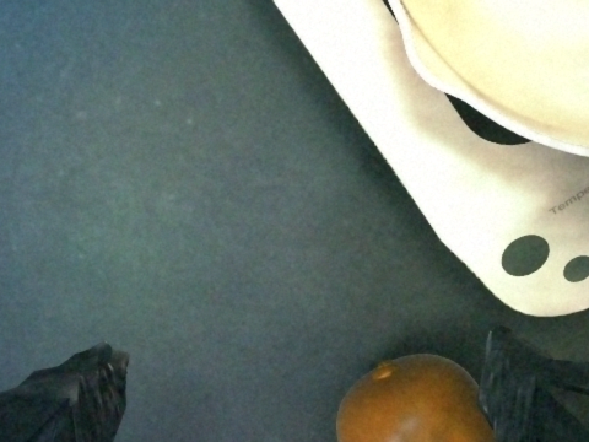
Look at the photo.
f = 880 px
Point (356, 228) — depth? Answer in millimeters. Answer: 251 mm.
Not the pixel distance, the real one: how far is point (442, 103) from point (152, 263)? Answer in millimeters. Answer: approx 99 mm
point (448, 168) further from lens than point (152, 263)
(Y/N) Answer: N
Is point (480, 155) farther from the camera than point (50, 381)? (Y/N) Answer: Y
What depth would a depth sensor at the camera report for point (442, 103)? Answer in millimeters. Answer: It's roughly 206 mm from the lens.
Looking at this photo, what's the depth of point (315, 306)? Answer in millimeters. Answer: 259 mm or so.
